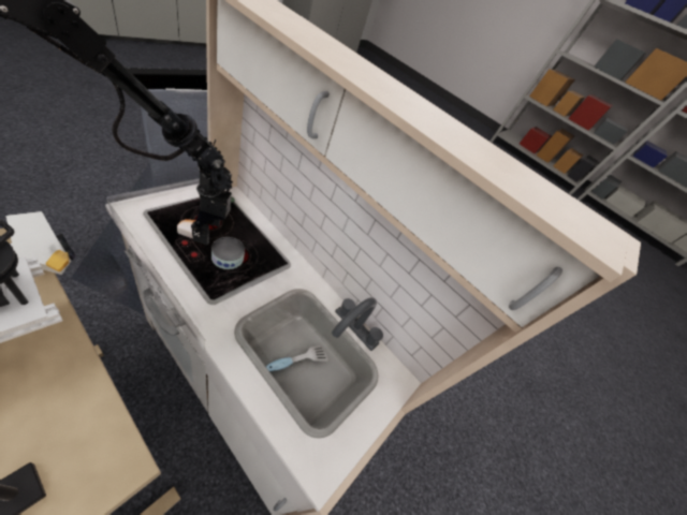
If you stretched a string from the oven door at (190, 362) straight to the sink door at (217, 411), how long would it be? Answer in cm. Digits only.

14.1

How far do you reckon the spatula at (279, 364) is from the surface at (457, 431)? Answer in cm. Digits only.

87.4

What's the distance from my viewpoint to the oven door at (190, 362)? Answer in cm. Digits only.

72.0

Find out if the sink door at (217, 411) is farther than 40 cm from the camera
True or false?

true

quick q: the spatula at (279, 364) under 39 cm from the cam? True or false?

false

